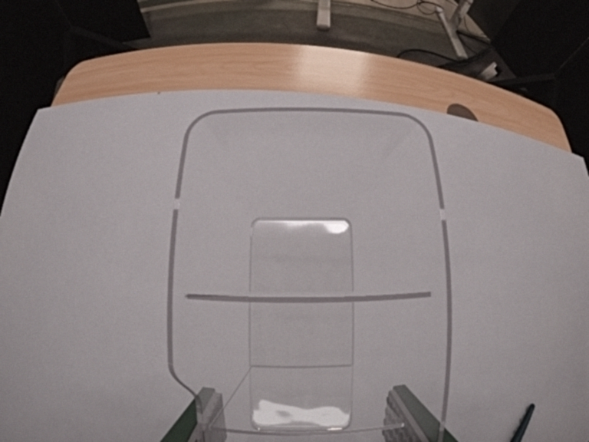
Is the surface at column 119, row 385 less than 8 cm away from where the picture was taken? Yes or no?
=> No.
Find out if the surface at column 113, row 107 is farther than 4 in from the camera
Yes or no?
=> Yes.
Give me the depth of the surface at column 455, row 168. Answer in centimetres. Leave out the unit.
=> 24.9
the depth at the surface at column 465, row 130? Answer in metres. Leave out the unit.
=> 0.264
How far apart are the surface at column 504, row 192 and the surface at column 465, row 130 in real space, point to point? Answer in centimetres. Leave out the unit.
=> 8.1
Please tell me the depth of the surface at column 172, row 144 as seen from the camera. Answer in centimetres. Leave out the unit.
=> 24.1
